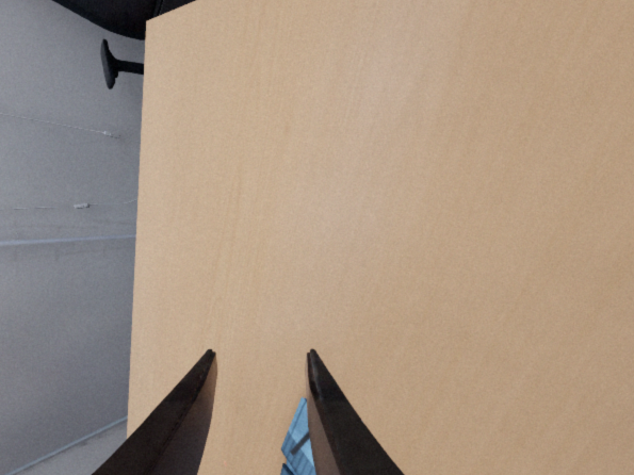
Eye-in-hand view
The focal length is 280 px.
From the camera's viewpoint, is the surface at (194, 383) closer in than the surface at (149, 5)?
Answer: Yes.
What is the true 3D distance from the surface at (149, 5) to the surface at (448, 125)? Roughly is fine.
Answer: 1.63 m.
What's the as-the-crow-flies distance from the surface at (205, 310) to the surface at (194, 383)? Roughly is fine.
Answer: 0.39 m.
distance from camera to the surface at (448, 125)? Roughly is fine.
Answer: 0.20 m.
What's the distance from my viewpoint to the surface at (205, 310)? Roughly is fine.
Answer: 0.43 m.
